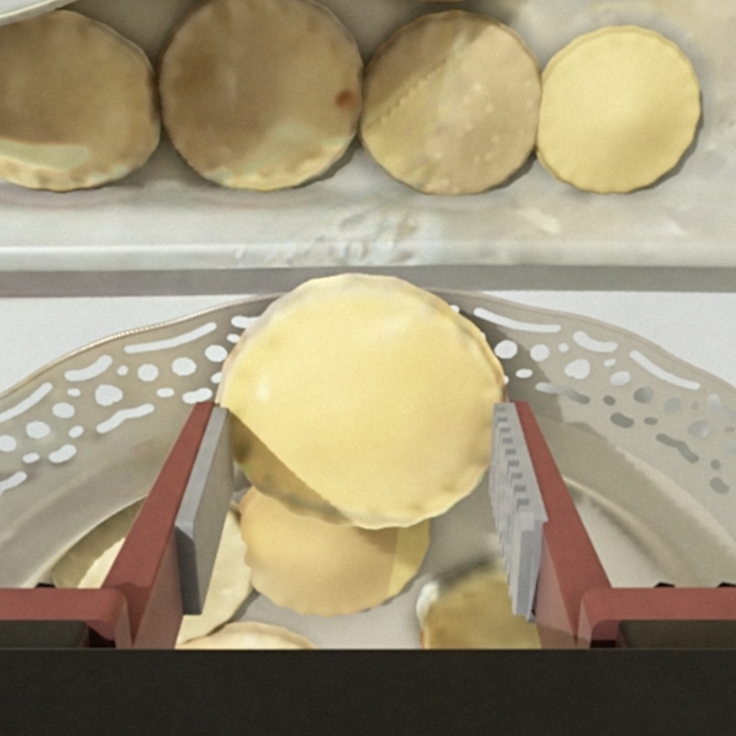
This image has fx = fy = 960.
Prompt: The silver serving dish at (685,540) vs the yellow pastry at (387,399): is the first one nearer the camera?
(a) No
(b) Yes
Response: (a) No

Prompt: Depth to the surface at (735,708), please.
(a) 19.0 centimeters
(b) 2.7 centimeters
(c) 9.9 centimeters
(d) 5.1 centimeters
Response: (c) 9.9 centimeters

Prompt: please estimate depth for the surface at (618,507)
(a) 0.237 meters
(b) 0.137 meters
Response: (a) 0.237 meters

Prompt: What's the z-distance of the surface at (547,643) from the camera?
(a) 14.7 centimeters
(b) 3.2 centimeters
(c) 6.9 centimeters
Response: (a) 14.7 centimeters

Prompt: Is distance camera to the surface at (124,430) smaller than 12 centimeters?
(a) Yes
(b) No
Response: (b) No

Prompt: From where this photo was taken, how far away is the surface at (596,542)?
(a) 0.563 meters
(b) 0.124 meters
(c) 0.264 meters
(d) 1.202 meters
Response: (c) 0.264 meters

